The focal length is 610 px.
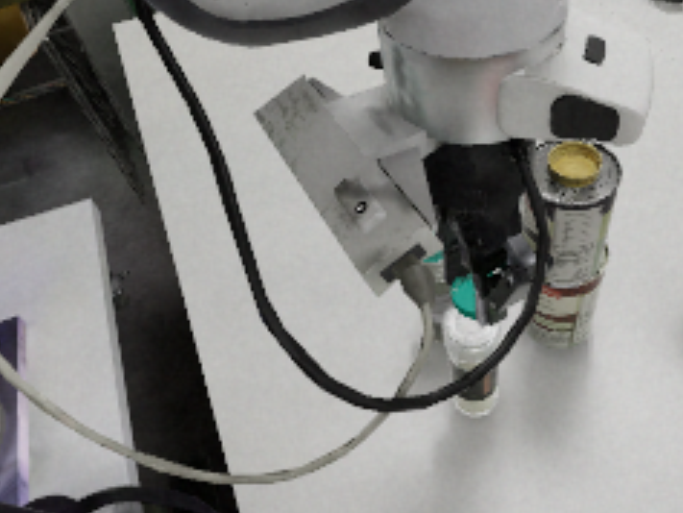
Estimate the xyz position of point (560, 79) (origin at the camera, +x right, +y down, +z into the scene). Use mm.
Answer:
(97, -76, 249)

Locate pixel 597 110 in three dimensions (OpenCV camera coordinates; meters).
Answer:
(0.115, -0.064, 0.250)

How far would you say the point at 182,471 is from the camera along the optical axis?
0.889 feet

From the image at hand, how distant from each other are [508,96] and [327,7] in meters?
0.086

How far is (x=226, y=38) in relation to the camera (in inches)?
9.69

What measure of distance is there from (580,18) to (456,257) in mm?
194

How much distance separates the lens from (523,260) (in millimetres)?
327

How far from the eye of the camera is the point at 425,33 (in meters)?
0.247

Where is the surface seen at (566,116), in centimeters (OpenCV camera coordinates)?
(10.3, -6.2, 25.8)

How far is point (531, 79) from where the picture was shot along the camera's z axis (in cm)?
24.8

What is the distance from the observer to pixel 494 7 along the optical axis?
0.232 meters

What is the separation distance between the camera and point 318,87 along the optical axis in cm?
32.9

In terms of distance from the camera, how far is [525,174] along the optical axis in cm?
28.5

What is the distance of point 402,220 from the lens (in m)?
0.253
